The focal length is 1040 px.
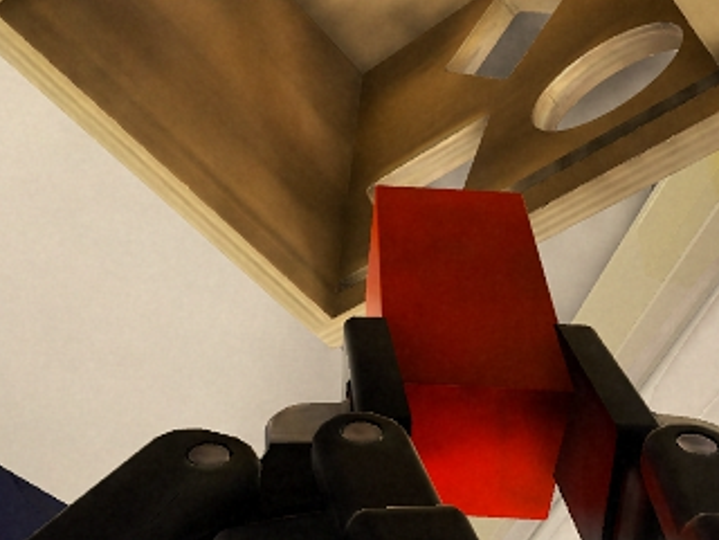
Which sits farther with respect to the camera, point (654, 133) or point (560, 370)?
point (654, 133)

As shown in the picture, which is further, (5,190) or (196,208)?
(5,190)

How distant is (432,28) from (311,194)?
0.09m

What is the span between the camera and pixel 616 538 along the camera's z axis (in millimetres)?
141

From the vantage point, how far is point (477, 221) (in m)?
0.20

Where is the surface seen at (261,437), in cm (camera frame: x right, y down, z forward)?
(-5.2, 8.8, 55.1)

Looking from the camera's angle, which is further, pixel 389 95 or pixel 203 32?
pixel 389 95

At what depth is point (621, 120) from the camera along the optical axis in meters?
0.26

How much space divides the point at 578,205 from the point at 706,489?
14.2cm

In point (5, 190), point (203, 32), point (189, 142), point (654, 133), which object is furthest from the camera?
point (5, 190)

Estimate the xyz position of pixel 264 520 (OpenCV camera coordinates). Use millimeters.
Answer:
(-11, 28, 118)

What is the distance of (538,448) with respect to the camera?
0.539 feet

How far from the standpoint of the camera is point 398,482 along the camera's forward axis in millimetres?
116

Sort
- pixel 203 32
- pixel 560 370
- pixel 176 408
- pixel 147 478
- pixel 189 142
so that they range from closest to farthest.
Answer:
pixel 147 478 → pixel 560 370 → pixel 189 142 → pixel 203 32 → pixel 176 408

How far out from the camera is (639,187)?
25.1 centimetres

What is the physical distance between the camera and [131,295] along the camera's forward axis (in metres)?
0.49

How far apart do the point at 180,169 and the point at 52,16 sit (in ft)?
0.16

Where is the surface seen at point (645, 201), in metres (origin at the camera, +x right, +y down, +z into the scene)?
(0.116, -0.028, 0.430)

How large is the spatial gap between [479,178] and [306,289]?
0.182 feet

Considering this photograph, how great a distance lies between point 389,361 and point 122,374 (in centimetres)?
39.6

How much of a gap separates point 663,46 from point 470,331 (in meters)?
0.15

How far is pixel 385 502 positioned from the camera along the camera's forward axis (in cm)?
11.2

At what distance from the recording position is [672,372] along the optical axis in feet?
1.07
